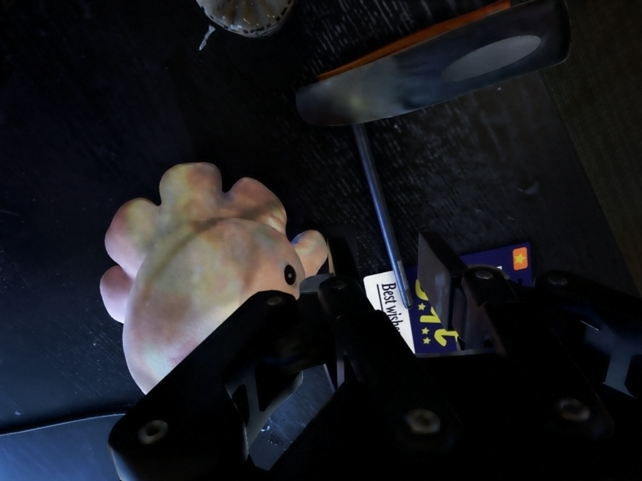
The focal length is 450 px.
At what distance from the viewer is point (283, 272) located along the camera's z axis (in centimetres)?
24.4

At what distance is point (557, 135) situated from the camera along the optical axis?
31.8 centimetres

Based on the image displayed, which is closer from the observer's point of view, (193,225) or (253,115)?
(193,225)

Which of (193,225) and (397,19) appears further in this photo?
(397,19)

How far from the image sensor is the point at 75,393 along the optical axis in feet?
1.28

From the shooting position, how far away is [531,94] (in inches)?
12.07

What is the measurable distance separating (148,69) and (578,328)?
0.28 m

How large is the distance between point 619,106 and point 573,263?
890mm

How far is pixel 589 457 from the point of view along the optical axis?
6.9cm

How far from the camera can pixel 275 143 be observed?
313mm

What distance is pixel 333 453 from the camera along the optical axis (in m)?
0.08

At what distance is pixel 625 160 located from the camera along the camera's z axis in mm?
1080

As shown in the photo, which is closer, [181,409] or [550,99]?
[181,409]

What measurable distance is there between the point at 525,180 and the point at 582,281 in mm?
231

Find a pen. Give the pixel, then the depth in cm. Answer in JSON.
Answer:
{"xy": [373, 178], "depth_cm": 31.6}

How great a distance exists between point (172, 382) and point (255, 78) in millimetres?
247

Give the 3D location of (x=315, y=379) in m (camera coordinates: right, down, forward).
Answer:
(-0.005, 0.123, 0.395)

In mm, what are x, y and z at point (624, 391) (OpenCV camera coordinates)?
(75, 37, 110)
